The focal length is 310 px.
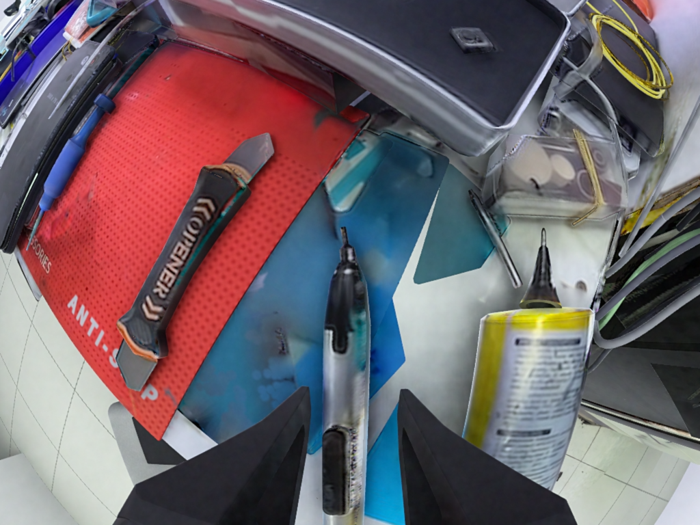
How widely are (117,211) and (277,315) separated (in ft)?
0.355

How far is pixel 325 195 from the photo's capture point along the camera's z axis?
0.131 metres

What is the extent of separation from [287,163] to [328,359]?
0.283 feet

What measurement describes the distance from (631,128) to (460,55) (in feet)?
0.342

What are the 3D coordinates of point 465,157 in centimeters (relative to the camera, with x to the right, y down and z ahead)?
(5.5, -5.0, 13.4)

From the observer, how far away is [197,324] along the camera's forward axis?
121 millimetres

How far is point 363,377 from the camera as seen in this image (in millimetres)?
105

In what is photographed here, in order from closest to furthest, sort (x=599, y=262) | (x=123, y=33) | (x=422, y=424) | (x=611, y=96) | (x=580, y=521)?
1. (x=422, y=424)
2. (x=611, y=96)
3. (x=599, y=262)
4. (x=123, y=33)
5. (x=580, y=521)

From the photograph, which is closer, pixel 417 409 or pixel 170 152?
pixel 417 409

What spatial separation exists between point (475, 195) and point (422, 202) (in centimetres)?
2.4

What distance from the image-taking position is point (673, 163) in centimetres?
6.5

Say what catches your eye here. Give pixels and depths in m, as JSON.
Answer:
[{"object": "blue screwdriver", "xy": [66, 162], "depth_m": 0.126}, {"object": "black phone", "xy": [82, 106], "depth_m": 0.128}, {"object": "clear small parts box", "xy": [584, 183], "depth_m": 0.108}]

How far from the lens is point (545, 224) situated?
0.128 meters

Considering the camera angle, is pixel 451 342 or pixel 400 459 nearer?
pixel 400 459

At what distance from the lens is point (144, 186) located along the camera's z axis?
13.3 centimetres

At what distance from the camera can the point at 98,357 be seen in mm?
119

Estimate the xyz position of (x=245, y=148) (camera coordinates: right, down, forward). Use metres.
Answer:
(-0.048, -0.052, 0.129)

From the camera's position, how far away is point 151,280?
0.376 ft
